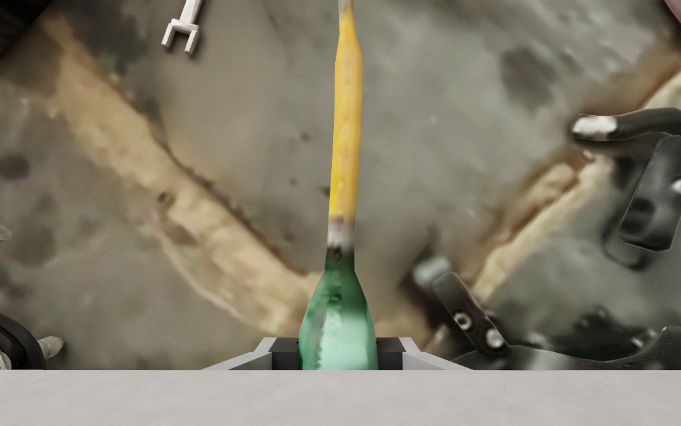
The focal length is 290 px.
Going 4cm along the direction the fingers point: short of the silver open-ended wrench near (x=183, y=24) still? yes
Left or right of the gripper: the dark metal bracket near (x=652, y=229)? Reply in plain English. Pretty sure it's right.
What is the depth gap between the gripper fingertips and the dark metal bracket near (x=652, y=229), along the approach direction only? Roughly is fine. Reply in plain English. Approximately 3cm.
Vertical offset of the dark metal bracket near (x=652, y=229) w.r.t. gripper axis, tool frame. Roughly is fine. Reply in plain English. 5cm up in the tool frame.
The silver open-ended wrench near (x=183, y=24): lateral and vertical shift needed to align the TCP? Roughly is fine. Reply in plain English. Shift it 10cm left and 18cm up.
